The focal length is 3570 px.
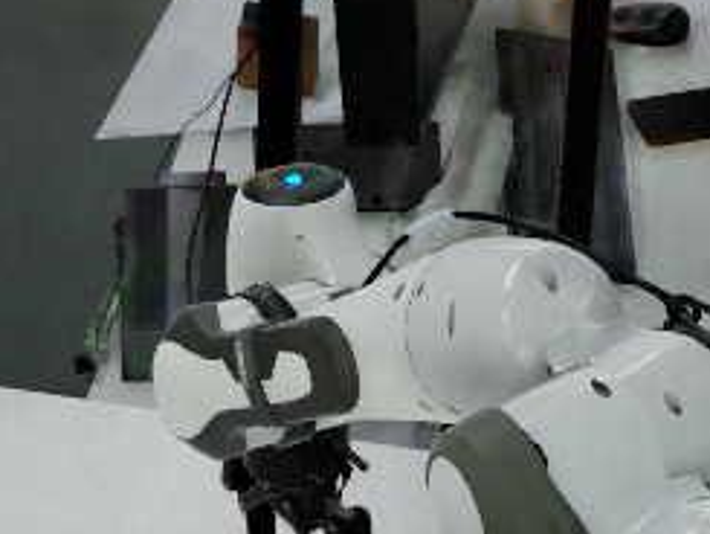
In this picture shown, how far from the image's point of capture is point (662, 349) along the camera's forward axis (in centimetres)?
198.0

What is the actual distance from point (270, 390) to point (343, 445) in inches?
10.09

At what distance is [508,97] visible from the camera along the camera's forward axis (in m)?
3.326

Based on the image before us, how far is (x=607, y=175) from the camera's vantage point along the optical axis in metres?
3.209

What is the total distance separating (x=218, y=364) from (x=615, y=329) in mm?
329

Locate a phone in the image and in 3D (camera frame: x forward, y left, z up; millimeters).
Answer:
[659,123], at (3297, -281, 132)

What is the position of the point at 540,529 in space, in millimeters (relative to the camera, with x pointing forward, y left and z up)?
(1905, -99, -140)

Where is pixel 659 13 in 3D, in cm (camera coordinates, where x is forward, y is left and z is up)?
(343.3, -29.2, 24.3)

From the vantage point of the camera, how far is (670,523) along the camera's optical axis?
1895 mm

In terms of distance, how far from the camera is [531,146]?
10.665 feet

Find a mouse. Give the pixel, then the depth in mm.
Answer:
(676,21), 3426 mm

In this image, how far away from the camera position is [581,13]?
250.9cm

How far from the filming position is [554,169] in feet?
10.549

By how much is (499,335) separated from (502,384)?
3.1cm

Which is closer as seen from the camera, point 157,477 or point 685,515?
point 685,515

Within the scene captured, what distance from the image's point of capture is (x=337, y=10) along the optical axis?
2.986 metres

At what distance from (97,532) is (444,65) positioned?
625mm
